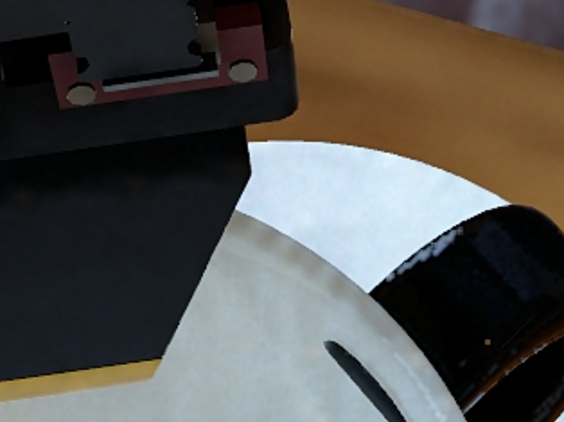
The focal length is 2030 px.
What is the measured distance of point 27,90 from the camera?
0.149m

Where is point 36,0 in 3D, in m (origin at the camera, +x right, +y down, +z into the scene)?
(-0.017, -0.014, 0.139)

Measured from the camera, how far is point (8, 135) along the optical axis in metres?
0.153

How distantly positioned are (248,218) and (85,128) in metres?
0.073

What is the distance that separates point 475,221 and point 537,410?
30 millimetres

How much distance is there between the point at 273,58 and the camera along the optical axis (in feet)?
0.493

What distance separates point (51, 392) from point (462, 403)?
0.046 metres

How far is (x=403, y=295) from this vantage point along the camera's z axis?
0.225 m

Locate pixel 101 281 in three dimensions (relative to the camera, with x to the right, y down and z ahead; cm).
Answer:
(-1.7, 0.7, 19.1)

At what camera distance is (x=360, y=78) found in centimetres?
36.7

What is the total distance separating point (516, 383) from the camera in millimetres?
247

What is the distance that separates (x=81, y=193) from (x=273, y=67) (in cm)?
3.4

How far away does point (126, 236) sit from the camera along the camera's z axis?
0.185 meters

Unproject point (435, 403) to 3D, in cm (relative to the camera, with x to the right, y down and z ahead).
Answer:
(1.6, 2.0, 21.3)

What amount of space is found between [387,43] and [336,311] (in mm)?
154

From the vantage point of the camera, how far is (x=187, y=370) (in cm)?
24.8

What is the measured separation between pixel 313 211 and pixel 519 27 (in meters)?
0.461

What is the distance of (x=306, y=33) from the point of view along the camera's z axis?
37.3 cm
